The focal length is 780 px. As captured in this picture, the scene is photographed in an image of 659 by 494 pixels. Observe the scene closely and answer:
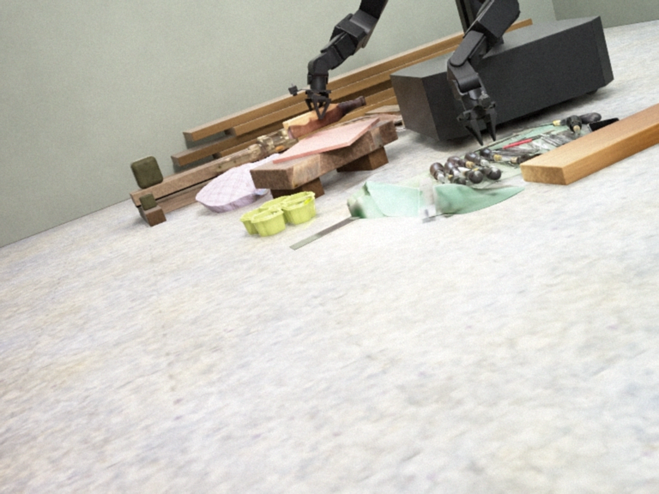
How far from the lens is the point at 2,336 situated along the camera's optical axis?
209.3 cm

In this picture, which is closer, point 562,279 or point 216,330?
point 562,279

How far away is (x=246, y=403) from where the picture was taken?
47.30 inches

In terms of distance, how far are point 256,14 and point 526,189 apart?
2556 mm

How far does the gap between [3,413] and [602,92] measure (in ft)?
6.782

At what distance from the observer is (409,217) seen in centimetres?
190.5

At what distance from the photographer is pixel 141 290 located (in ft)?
6.828

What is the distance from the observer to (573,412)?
2.940 feet

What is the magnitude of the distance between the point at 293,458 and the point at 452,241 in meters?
0.748

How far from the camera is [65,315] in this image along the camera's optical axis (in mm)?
2091

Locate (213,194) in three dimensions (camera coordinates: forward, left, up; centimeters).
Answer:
(277.1, 41.4, 18.8)

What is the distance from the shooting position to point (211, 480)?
1014 millimetres

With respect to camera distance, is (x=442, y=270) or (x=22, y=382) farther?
(x=22, y=382)

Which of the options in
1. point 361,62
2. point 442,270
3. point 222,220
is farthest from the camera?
point 361,62

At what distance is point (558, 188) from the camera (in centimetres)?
173.7

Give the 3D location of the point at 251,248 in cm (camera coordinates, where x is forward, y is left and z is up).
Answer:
(212.5, 21.2, -0.4)

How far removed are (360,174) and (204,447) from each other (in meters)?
1.608
